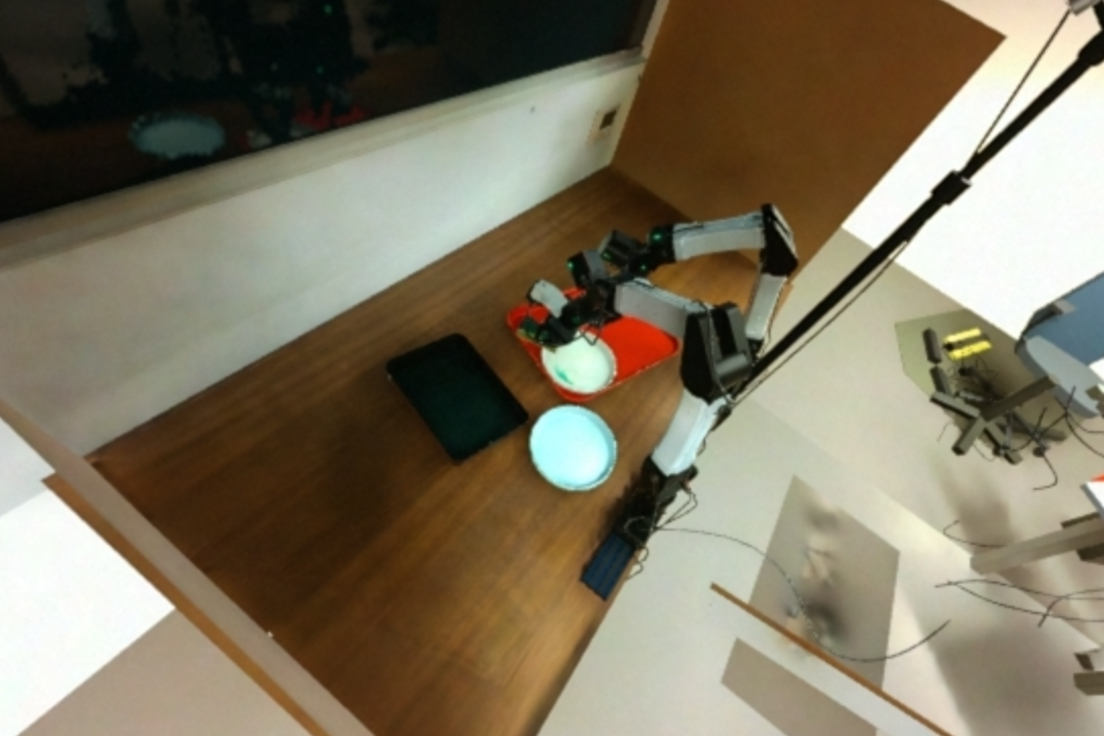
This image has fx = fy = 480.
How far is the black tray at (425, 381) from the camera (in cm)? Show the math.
Actual size: about 26.3 cm
Edges: (421, 345), (494, 445)
Size in pixels = sqrt((494 - 421)^2 + (445 - 345)^2) = 124 px
Depth = focal length * actual size / size in pixels = 480 * 26.3 / 124 = 101.8 cm
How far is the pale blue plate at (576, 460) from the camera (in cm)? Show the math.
Actual size: about 18.3 cm
Edges: (530, 447), (615, 447)
Size in pixels = 615 - 530 = 85 px
Depth = focal length * actual size / size in pixels = 480 * 18.3 / 85 = 103.3 cm
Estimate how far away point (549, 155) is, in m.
1.37
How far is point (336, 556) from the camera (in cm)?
77.8
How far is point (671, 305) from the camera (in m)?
0.74
